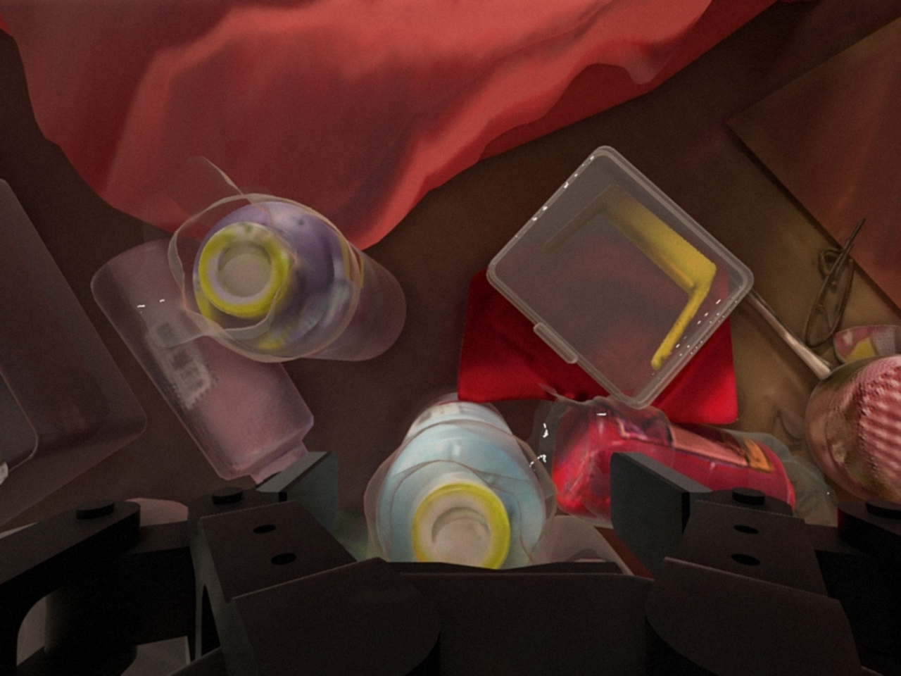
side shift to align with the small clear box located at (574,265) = 5 cm to the right
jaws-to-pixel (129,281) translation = 14 cm to the left / 7 cm up / 6 cm forward
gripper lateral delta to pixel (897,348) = 23 cm to the right
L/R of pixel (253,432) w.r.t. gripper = left
